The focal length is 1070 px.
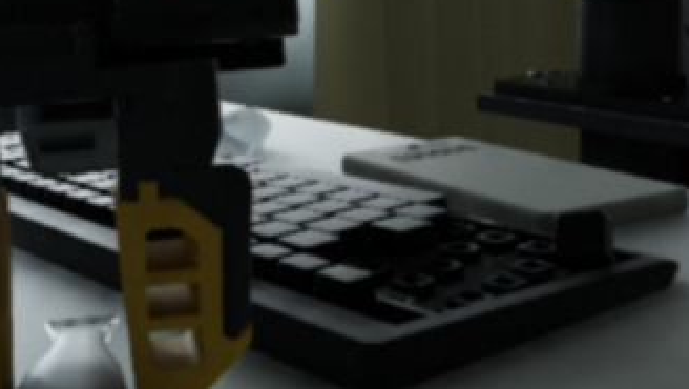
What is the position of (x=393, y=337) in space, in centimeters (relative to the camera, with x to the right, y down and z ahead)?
(1.2, 3.8, 28.9)

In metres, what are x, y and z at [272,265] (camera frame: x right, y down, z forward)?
(-0.023, 0.023, 0.339)

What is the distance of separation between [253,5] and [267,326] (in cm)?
13.7

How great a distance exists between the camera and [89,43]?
19.2 centimetres

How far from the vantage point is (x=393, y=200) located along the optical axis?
16.54 inches

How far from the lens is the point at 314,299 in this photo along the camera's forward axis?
0.32 meters

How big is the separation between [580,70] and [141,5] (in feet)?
1.82

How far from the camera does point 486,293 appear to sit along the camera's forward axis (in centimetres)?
35.3

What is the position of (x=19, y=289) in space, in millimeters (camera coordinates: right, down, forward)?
(-122, 36, 390)

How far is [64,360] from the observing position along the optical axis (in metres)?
0.24

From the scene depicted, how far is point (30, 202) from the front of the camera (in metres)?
0.46

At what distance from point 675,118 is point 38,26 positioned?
51.6cm

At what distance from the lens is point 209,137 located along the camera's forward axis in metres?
0.20

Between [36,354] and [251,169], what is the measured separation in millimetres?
182

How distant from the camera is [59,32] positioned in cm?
19.3

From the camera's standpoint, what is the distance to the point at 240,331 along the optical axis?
220 mm
